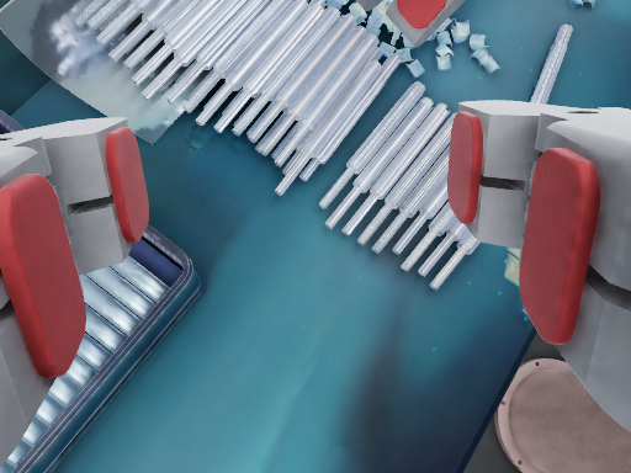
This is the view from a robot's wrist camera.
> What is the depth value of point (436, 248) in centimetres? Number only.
31.7
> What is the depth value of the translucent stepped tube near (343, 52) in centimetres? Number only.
32.8
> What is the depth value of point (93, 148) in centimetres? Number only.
10.4
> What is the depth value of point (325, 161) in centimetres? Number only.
32.3
